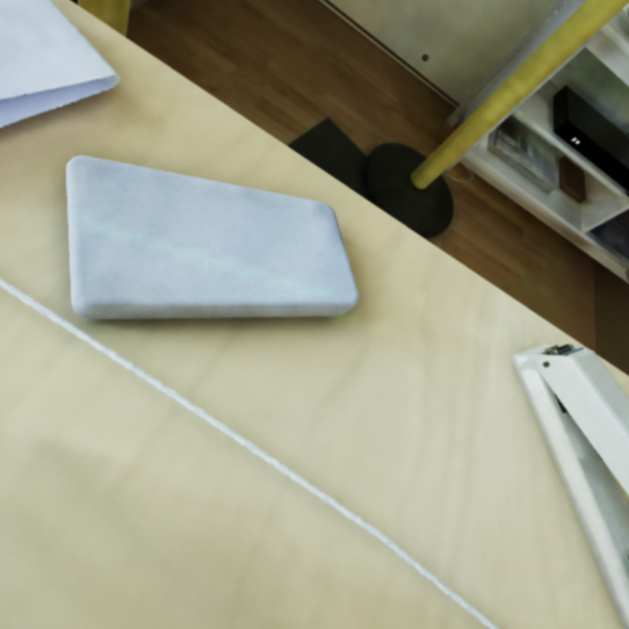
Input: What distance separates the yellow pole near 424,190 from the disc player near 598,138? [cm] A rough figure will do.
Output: The distance from the yellow pole near 424,190 to the disc player near 598,138 is 56 centimetres.
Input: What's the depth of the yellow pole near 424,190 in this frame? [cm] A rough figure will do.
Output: The yellow pole near 424,190 has a depth from the camera of 136 centimetres.
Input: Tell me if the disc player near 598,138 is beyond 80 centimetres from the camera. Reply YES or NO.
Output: YES.
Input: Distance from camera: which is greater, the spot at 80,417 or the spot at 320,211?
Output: Looking at the spot at 80,417 and the spot at 320,211, the one further back is the spot at 320,211.
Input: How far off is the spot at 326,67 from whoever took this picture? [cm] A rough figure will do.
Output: In camera coordinates, the spot at 326,67 has a depth of 145 centimetres.
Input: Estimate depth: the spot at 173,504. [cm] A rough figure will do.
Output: Along the camera's viewing axis, the spot at 173,504 is 15 centimetres out.
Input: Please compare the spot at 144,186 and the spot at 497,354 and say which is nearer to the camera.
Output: In the depth comparison of the spot at 144,186 and the spot at 497,354, the closer one is the spot at 144,186.
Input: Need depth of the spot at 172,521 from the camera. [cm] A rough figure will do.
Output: The spot at 172,521 has a depth from the camera of 15 centimetres.
